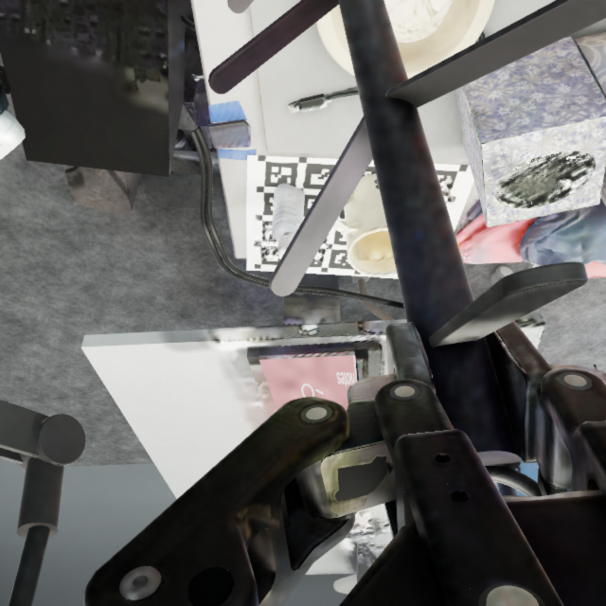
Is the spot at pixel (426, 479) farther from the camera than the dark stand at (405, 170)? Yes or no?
No.

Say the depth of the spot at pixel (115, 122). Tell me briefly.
The z-distance from the camera to the spot at pixel (115, 122) is 1018 mm.

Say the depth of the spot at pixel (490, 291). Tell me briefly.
From the lens, the spot at pixel (490, 291) is about 94 mm away.

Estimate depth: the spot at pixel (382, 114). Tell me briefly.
Looking through the camera, the spot at pixel (382, 114) is about 212 mm away.

